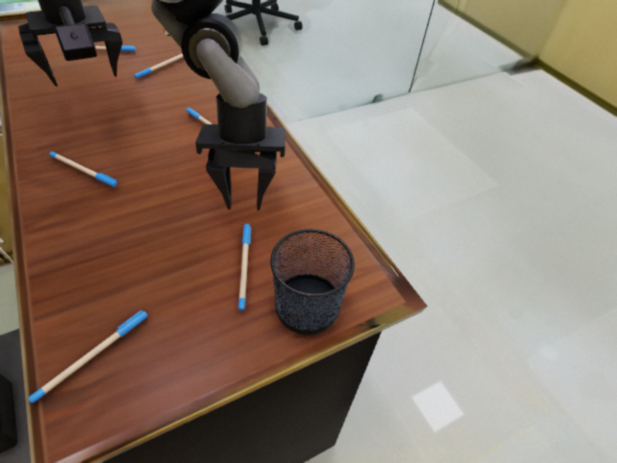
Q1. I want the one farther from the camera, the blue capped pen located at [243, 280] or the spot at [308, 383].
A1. The spot at [308, 383]

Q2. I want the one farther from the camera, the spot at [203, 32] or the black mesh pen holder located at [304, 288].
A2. The black mesh pen holder located at [304, 288]

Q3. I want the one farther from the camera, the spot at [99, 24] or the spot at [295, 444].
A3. The spot at [295, 444]

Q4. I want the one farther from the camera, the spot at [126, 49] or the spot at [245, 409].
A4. The spot at [126, 49]

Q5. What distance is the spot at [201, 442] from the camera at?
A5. Approximately 60 cm

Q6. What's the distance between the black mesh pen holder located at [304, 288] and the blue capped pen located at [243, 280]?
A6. Approximately 8 cm

